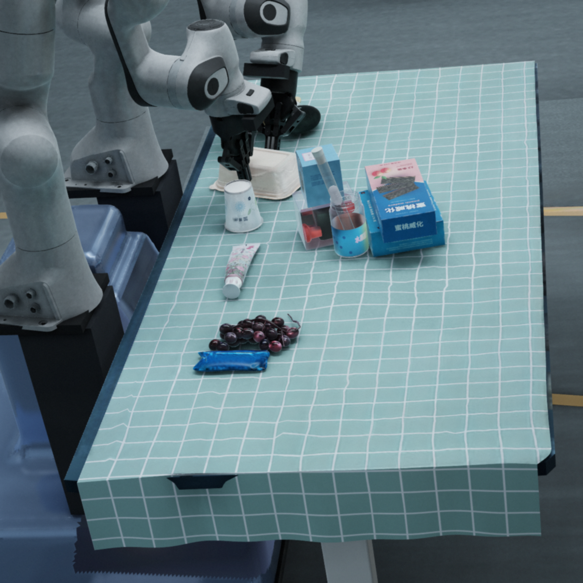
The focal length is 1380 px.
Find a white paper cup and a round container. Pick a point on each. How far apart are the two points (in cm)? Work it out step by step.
White paper cup: at (235, 212), depth ≈ 261.5 cm
Round container: at (341, 217), depth ≈ 245.0 cm
Difference across the image ≈ 19.6 cm
Depth difference = 261.5 − 245.0 = 16.5 cm
Distance = √(difference across the image² + depth difference²) = √(19.6² + 16.5²) = 25.6 cm
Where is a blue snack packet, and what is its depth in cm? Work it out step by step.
Position in the image: (210, 360)
Edge pixels: (199, 360), (267, 360)
Size in the image = 267 − 199 = 68 px
Real size ≈ 11.3 cm
Depth = focal length × real size / size in the image = 1380 × 11.3 / 68 = 229.3 cm
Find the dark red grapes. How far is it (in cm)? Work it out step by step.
Position in the image: (261, 325)
Edge pixels: (220, 335), (298, 331)
Size in the image = √((298 − 220)² + (335 − 331)²) = 78 px
Real size ≈ 13.5 cm
Depth = focal length × real size / size in the image = 1380 × 13.5 / 78 = 238.8 cm
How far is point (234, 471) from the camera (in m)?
2.028
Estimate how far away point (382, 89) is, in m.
3.098
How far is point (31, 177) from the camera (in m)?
2.217
